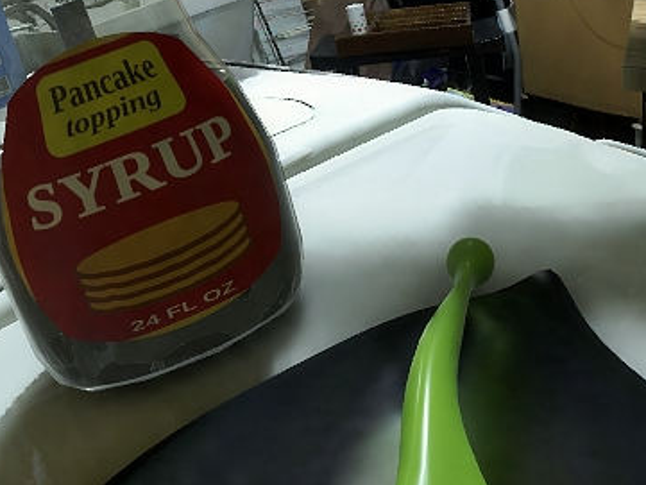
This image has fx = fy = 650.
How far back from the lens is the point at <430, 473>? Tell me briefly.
12.5 cm.
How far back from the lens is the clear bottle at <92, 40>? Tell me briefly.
15.2 cm.
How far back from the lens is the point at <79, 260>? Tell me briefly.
16.9 cm.
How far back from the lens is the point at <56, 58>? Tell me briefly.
15.0 cm.
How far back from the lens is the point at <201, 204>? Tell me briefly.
17.9 cm.
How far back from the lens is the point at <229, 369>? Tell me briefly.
20.2 cm.
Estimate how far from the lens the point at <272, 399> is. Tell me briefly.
About 17.2 cm.
